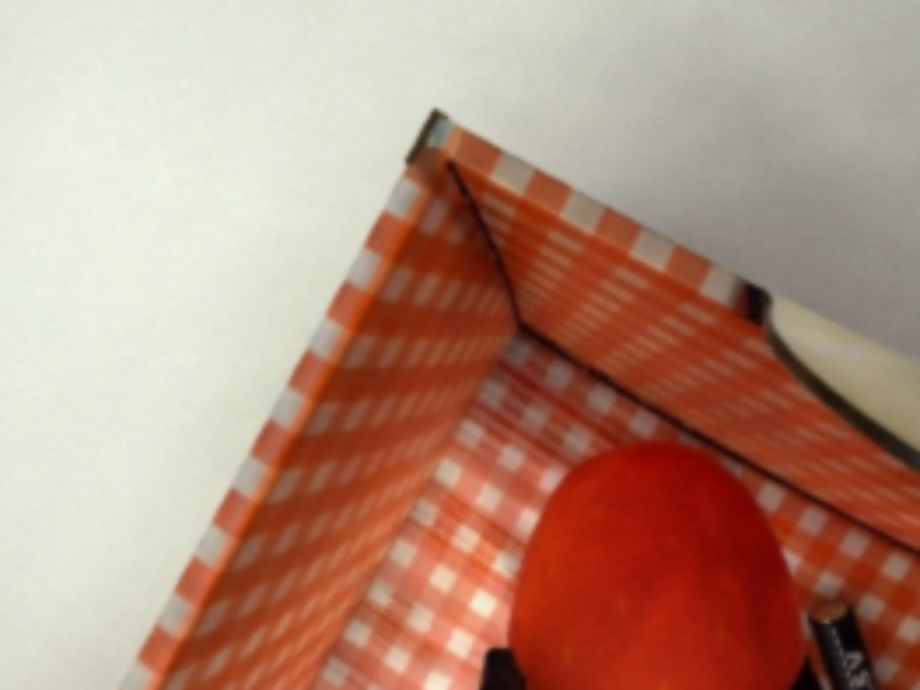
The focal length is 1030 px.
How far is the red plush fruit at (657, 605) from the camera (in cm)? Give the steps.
Real size ≈ 4.5 cm
Edges: (510, 605), (796, 605)
Size in pixels = 796 - 510 = 286 px
Distance = focal length × real size / size in pixels = 1030 × 4.5 / 286 = 16.2 cm
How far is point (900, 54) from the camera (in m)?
0.232
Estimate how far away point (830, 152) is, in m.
0.233
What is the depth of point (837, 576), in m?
0.225
